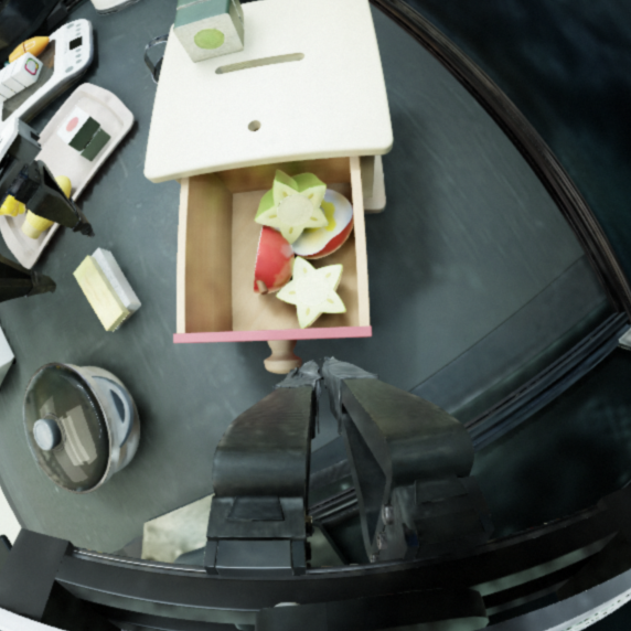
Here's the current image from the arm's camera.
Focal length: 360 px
Tell me the distance between the camera and the round cookware at (73, 458).
Answer:
Roughly 0.236 meters.
Is pixel (252, 403) or is the green toy vegetable at (297, 196) the farther one from the camera?
Answer:
Pixel (252, 403) is the farther one.
From the camera's point of view, which is nearer: pixel (524, 128) or pixel (98, 186)?
Answer:
Pixel (524, 128), it seems.
How do pixel (302, 436) and the toy food block at (206, 36) compare, which is closer to the camera?
Answer:
Pixel (302, 436) is the nearer one.
What depth would a depth sensor at the camera report for pixel (533, 427)?
Answer:
Around 0.262 meters.
depth from camera for pixel (108, 314)
Answer:
Around 0.281 meters.
